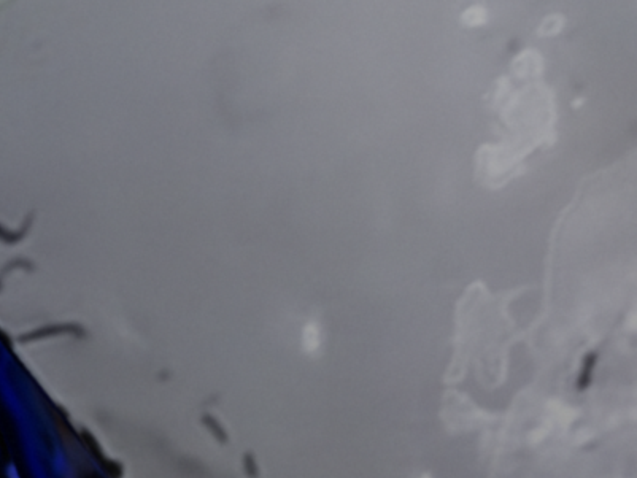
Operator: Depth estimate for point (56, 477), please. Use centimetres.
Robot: About 27.3 centimetres from the camera.
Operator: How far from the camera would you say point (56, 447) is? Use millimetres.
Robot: Looks like 283 millimetres.
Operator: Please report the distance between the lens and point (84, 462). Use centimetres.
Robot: Roughly 30.0 centimetres from the viewpoint.
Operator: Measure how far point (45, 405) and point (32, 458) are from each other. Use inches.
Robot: My estimate is 1.2 inches.
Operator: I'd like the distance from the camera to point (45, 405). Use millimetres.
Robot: It's roughly 288 millimetres from the lens.
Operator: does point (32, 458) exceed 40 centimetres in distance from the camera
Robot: no
